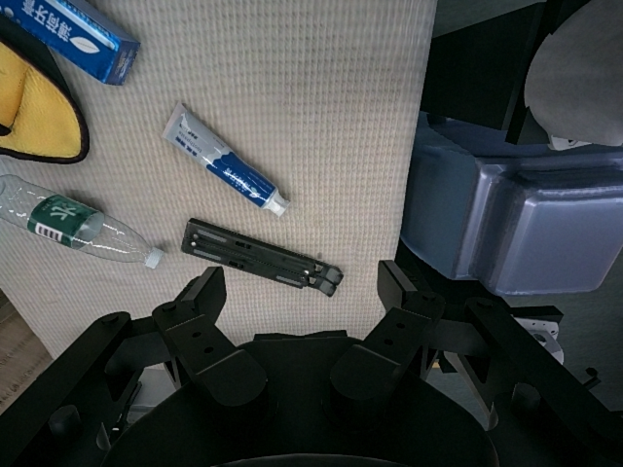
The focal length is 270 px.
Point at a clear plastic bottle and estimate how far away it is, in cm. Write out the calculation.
Location: (27, 215)
Edge pixels: (63, 244), (81, 203)
Span in pixels = sqrt((81 - 63)**2 + (244 - 203)**2) = 45 px
Physical span ~ 6.3 cm
Depth = focal length * physical span / span in pixels = 270 * 6.3 / 45 = 37.8 cm
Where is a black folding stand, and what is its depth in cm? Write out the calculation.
Location: (200, 246)
Edge pixels: (184, 233), (337, 284)
Span in pixels = sqrt((337 - 184)**2 + (284 - 233)**2) = 161 px
Physical span ~ 27.3 cm
Depth = focal length * physical span / span in pixels = 270 * 27.3 / 161 = 45.8 cm
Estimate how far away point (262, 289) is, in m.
0.511
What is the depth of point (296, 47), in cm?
32.4
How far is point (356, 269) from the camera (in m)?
0.489
